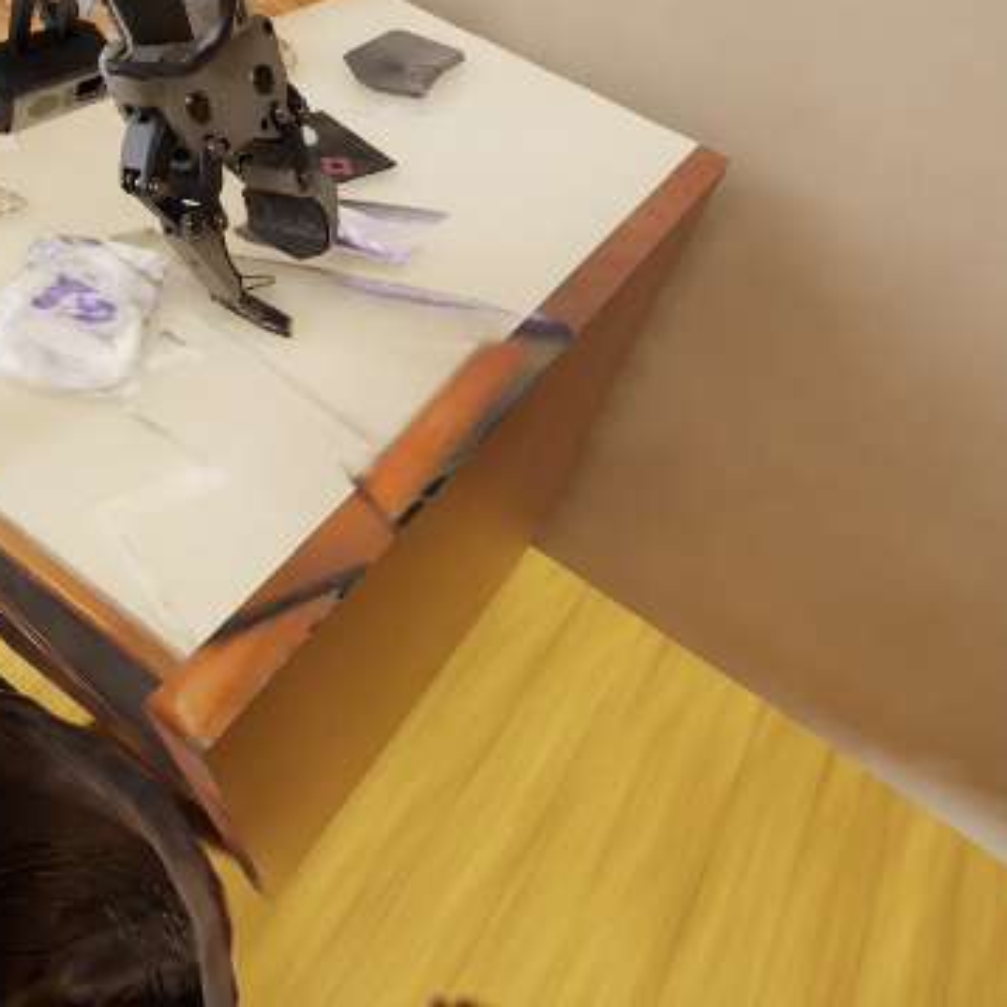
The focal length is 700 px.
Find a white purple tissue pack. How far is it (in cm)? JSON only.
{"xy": [71, 279], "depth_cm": 38.8}
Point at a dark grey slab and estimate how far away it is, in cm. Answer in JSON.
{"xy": [420, 68], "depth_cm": 57.3}
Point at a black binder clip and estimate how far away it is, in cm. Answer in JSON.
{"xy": [285, 327], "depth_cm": 39.3}
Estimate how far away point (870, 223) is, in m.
0.61
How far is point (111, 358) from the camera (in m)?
0.36
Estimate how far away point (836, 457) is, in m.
0.77
